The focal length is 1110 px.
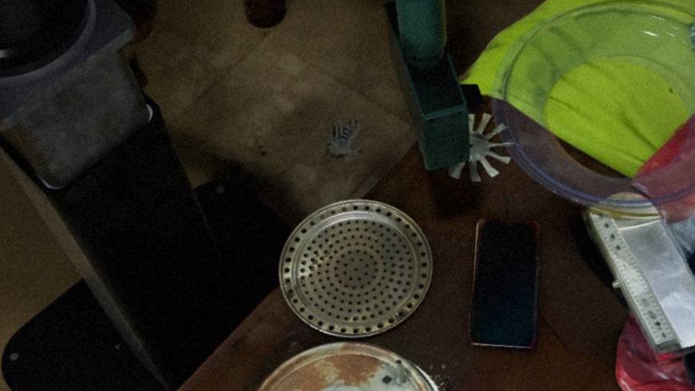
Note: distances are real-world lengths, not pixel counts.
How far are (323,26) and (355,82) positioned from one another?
0.169m

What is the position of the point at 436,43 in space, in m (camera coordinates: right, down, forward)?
(0.083, -0.140, 1.022)

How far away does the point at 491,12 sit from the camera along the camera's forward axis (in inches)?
93.71

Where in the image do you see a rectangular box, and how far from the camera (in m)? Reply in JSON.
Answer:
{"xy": [637, 257], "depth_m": 1.192}

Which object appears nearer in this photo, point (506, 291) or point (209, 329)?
point (506, 291)

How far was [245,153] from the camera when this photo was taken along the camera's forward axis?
225.2 cm

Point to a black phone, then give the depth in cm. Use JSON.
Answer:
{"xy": [518, 260], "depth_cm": 122.0}

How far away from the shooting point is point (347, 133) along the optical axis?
7.395 ft

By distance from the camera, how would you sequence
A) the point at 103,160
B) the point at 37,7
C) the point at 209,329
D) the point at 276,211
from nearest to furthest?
the point at 37,7
the point at 103,160
the point at 209,329
the point at 276,211

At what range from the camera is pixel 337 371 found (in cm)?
109.8

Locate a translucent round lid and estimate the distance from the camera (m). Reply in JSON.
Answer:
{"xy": [610, 32], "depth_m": 1.338}

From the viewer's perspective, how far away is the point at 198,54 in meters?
2.395

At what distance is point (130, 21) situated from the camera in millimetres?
973

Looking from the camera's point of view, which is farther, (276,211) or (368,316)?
(276,211)

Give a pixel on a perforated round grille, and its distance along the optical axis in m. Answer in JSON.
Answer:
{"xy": [297, 265], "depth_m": 1.250}

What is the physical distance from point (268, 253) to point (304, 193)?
0.516 m

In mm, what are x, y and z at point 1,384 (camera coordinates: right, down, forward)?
(-640, 349, 2040)

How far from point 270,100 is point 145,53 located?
315 mm

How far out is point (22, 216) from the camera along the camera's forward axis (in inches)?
87.57

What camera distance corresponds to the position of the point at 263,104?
7.581ft

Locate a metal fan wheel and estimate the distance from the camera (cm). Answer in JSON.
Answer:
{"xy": [477, 137], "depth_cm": 131.5}

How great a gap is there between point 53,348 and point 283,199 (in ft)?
2.195
